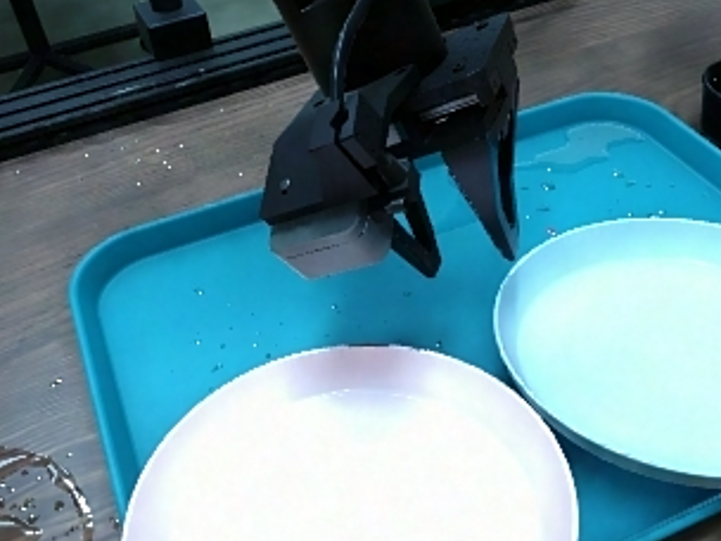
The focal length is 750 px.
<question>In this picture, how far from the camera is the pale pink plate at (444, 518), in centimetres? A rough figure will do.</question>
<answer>31 cm</answer>
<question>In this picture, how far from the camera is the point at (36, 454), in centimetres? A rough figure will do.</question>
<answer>37 cm</answer>
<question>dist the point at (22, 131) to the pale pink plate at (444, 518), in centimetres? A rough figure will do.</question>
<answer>42 cm</answer>
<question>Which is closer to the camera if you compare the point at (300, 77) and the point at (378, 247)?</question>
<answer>the point at (378, 247)</answer>
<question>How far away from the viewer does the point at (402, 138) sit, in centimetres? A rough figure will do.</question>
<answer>31 cm</answer>
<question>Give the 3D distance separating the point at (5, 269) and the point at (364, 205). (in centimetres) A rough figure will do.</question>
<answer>30 cm</answer>
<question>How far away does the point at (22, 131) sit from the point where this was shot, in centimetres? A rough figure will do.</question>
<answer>55 cm</answer>
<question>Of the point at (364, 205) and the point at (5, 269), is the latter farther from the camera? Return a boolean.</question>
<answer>true</answer>
